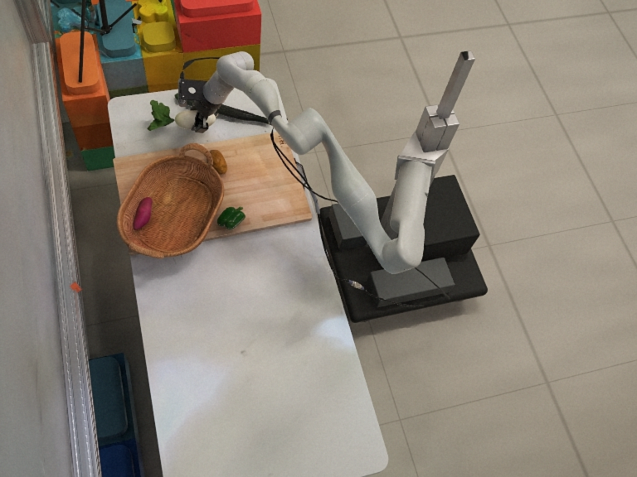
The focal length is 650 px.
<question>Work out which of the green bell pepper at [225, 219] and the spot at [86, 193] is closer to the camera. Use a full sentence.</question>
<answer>Between the green bell pepper at [225, 219] and the spot at [86, 193], the one that comes first in depth is the green bell pepper at [225, 219].</answer>
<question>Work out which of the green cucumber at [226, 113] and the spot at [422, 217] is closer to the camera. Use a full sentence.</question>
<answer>Between the green cucumber at [226, 113] and the spot at [422, 217], the one that comes first in depth is the spot at [422, 217].</answer>
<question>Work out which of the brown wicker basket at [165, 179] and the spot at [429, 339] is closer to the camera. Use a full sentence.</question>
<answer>Between the brown wicker basket at [165, 179] and the spot at [429, 339], the one that comes first in depth is the brown wicker basket at [165, 179].</answer>
